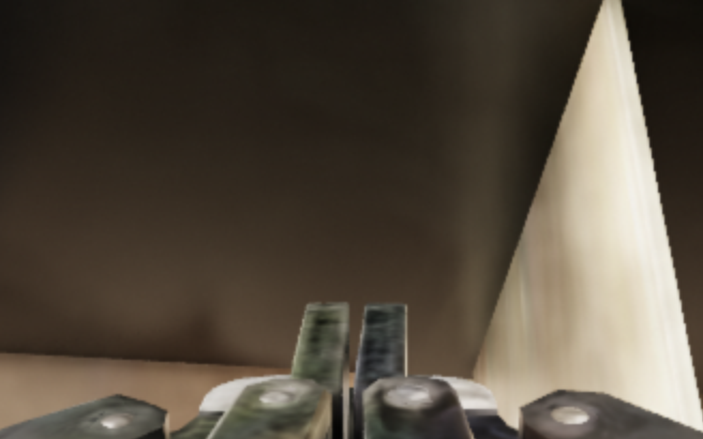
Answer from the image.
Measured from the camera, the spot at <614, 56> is 206 millimeters away.
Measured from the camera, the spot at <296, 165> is 283 millimeters away.
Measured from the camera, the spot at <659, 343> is 167 millimeters away.
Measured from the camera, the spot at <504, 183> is 284 millimeters away.
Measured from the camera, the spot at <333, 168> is 283 millimeters away.
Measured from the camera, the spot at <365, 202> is 298 millimeters away.
